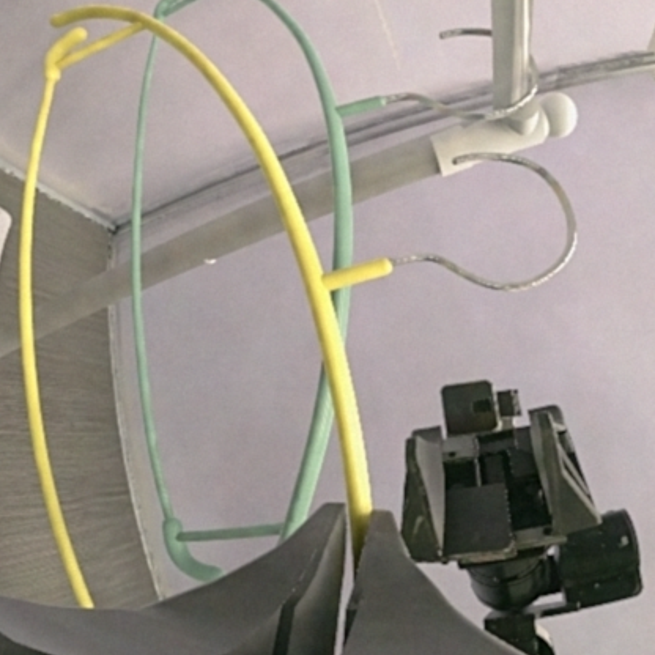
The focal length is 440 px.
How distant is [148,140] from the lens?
1.776 feet

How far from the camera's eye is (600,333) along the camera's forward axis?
0.458 metres

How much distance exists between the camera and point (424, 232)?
54.8cm

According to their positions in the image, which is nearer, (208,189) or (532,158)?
(532,158)

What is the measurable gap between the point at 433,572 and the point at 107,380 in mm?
503

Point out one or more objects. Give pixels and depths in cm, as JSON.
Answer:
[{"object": "yellow hanger", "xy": [315, 296], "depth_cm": 12.1}, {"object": "green hanger", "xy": [304, 477], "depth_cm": 14.4}]

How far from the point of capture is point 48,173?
0.548 m

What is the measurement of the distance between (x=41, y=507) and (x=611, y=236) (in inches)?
30.09

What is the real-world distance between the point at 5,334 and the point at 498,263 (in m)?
0.534

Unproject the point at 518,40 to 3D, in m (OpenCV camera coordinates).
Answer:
(0.069, -0.106, 0.128)

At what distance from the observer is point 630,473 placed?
42.2 cm

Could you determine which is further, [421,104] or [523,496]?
[421,104]

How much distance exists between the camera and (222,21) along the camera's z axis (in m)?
0.379

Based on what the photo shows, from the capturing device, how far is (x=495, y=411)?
11.91 inches

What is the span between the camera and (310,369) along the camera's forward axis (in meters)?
0.569

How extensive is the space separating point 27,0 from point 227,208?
0.420 meters

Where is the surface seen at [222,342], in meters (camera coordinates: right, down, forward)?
(-0.148, 0.023, 0.617)

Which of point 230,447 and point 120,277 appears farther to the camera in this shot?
point 230,447
